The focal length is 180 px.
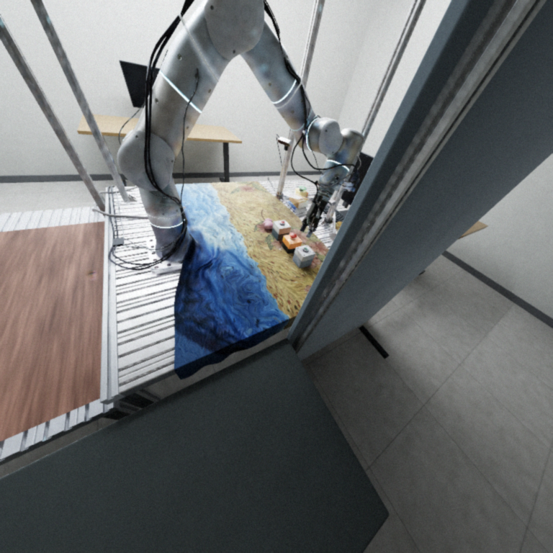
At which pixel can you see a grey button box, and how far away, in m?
(303,260), 0.852 m

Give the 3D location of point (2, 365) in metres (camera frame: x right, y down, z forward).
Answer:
(-0.820, 0.266, 0.544)

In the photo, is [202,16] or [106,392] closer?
[202,16]

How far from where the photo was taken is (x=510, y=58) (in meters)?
0.242

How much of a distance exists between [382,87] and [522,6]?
81.7 centimetres

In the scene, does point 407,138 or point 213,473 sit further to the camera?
point 213,473

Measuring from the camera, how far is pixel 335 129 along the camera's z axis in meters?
0.629

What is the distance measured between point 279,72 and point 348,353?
1598 millimetres

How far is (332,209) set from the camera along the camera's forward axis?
3.691 feet

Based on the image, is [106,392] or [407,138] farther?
[106,392]

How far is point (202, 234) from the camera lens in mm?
923

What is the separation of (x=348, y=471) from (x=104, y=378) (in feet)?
2.289

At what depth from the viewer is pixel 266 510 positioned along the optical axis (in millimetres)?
420

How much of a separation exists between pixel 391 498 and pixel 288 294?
1.222m

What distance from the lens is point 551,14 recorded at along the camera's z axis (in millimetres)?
224

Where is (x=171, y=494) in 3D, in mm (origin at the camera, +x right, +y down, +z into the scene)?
(-238, 495, 413)

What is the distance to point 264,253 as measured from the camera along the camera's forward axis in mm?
926

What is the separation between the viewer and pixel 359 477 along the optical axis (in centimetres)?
48.2
